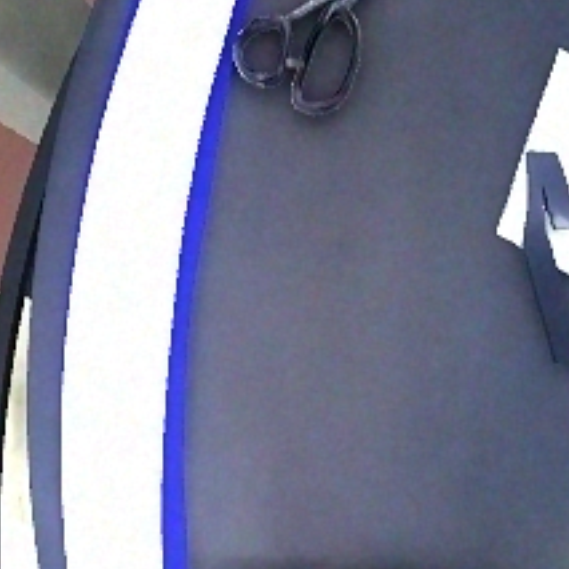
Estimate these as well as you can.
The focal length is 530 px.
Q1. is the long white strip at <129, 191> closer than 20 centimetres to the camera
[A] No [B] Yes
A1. [A]

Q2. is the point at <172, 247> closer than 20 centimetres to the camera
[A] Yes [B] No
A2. [B]

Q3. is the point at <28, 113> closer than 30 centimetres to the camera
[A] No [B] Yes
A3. [A]

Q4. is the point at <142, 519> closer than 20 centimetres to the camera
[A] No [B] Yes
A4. [A]

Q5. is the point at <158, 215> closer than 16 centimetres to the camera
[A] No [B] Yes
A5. [A]

